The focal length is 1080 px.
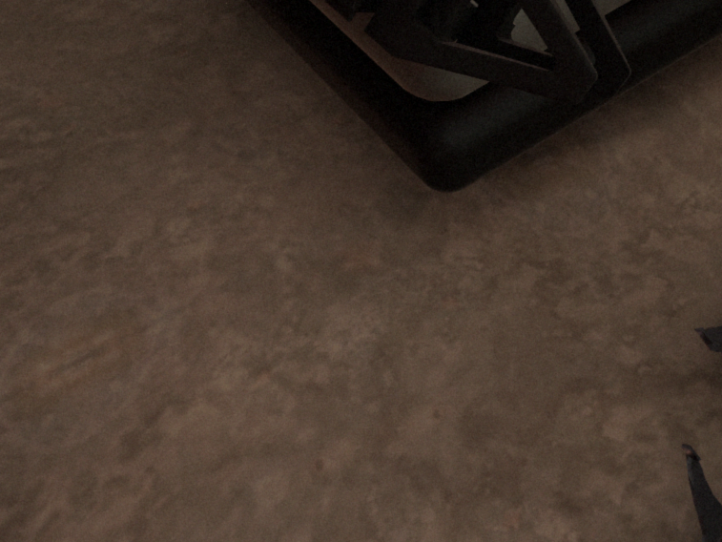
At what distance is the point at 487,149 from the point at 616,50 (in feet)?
0.988

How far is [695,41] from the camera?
0.794 meters

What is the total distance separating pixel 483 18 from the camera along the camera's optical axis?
0.475 meters

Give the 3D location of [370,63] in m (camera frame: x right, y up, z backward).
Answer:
(0.007, 0.150, -0.782)

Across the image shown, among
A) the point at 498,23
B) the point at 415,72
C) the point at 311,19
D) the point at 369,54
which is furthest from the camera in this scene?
the point at 311,19

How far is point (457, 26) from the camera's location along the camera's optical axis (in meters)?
0.477

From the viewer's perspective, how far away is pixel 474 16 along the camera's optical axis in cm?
47.7

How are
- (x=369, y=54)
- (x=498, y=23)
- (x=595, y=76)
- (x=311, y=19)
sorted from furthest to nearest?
1. (x=311, y=19)
2. (x=369, y=54)
3. (x=498, y=23)
4. (x=595, y=76)

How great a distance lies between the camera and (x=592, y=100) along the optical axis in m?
0.773

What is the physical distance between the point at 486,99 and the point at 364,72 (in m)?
0.099

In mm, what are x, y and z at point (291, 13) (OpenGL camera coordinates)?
(-55, 202, -850)

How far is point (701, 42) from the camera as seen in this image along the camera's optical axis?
0.799 metres

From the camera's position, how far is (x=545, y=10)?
40.7 cm

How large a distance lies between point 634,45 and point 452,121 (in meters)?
0.147

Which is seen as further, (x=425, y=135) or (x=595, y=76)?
(x=425, y=135)

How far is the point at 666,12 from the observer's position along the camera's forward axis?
765mm

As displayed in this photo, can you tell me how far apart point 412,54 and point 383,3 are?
0.075 ft

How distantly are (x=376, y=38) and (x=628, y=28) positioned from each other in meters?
0.384

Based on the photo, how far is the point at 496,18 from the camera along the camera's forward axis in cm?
47.2

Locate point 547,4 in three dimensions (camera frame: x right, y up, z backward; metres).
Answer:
(0.070, 0.100, -0.406)

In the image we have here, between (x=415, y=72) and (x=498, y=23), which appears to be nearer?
(x=498, y=23)

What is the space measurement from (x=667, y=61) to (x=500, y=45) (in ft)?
1.188

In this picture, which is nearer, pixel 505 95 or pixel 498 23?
pixel 498 23
